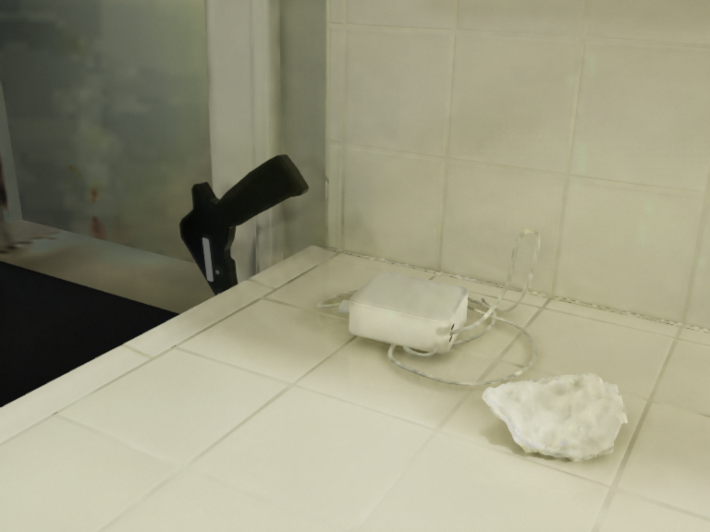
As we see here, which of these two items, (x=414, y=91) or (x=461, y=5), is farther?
(x=414, y=91)

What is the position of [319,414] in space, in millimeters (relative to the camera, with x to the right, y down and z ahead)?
(-23, 97, 506)

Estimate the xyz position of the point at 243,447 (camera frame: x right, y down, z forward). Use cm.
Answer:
(-6.8, 11.1, 47.0)

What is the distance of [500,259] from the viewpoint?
70.3 cm

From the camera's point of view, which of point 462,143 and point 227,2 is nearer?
point 462,143

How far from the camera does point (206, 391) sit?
53.1cm

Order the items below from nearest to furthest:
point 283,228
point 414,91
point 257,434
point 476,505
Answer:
point 476,505 < point 257,434 < point 414,91 < point 283,228

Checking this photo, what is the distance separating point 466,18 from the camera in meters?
0.649

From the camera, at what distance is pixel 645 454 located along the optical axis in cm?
46.9

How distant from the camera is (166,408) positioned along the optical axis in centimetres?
50.9

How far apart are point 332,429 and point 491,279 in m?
0.281

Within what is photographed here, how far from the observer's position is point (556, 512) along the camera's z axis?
418 millimetres

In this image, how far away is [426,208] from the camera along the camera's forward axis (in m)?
0.725

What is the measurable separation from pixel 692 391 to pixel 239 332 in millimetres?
340

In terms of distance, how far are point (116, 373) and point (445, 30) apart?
391 millimetres

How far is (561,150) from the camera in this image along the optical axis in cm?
64.4

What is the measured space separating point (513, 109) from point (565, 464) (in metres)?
0.318

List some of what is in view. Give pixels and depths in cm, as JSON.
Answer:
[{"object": "white power adapter", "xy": [410, 319], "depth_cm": 57.4}]
